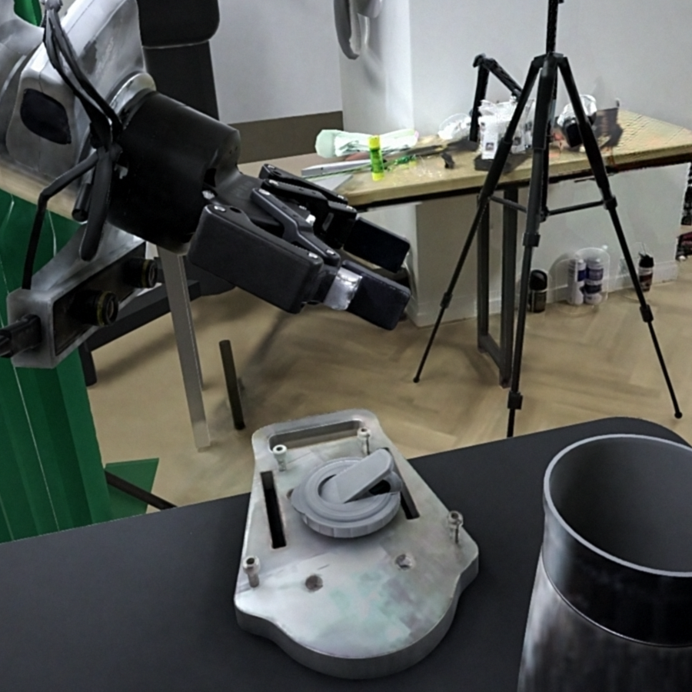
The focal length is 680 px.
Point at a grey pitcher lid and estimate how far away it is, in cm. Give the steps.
Pixel: (373, 493)
Edges: (295, 509), (401, 485)
Span in pixels = sqrt((401 - 295)^2 + (509 - 485)^2) = 109 px
Actual span ≈ 9.2 cm
Depth = focal length * actual span / span in pixels = 680 * 9.2 / 109 = 57.4 cm
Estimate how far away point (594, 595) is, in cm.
25.9
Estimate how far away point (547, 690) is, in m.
0.296
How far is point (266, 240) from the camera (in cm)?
29.9
